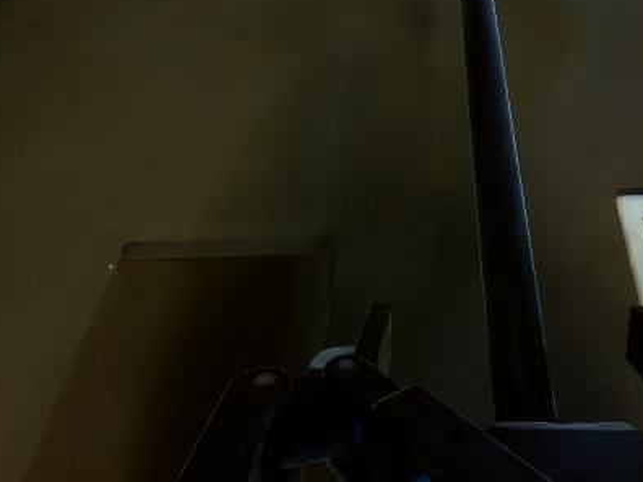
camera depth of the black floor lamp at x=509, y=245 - 0.149 m.
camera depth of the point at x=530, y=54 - 0.401 m.
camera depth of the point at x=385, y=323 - 0.134 m.
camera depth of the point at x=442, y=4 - 0.479 m.
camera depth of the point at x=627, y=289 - 0.278 m.
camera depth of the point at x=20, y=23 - 0.734 m.
